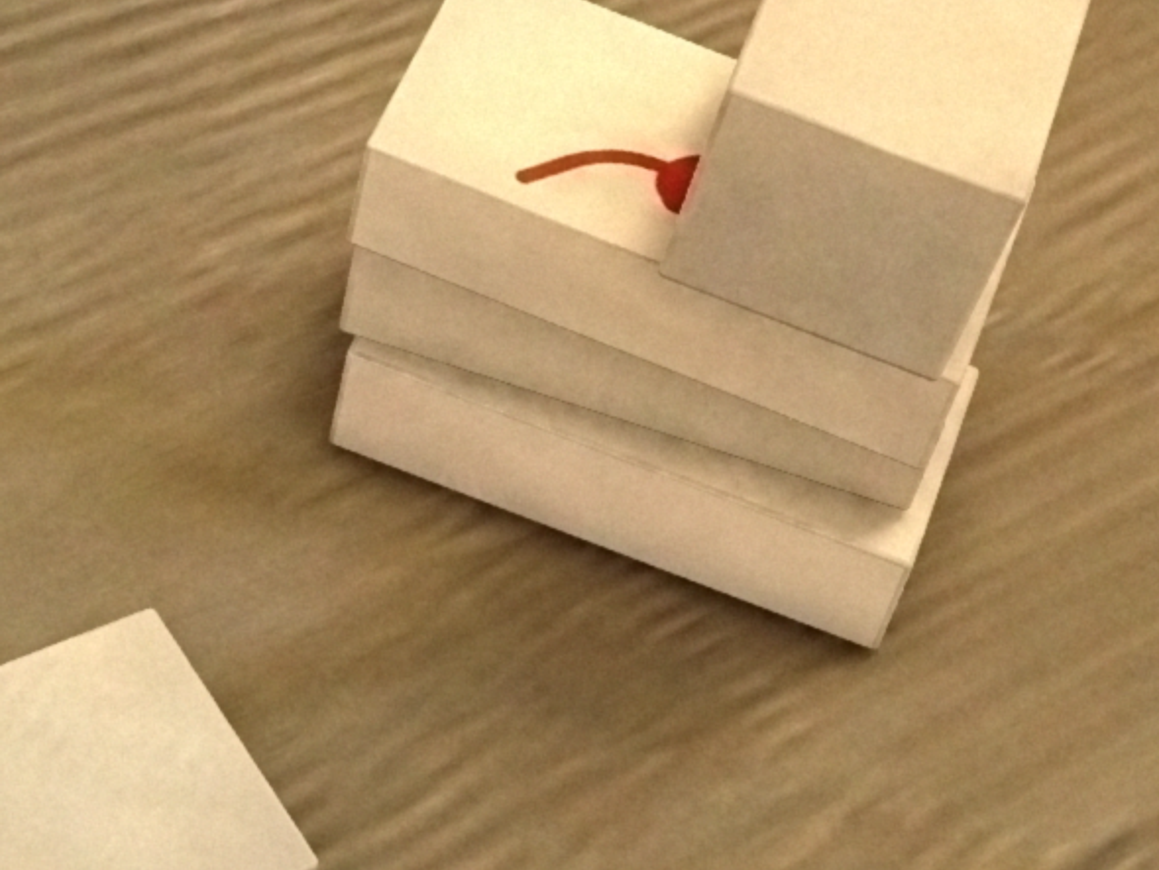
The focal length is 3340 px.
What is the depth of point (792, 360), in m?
0.320
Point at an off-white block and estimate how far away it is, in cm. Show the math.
Position in the image: (890, 138)
Opposite edges: (733, 68), (1033, 185)
Size in pixels = sqrt((1033 - 733)^2 + (185 - 68)^2) = 322 px
Physical size: about 2.8 cm
Depth = focal length * physical size / size in pixels = 3340 * 2.8 / 322 = 29.0 cm
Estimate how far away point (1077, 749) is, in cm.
34.5
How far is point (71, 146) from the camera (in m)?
0.370
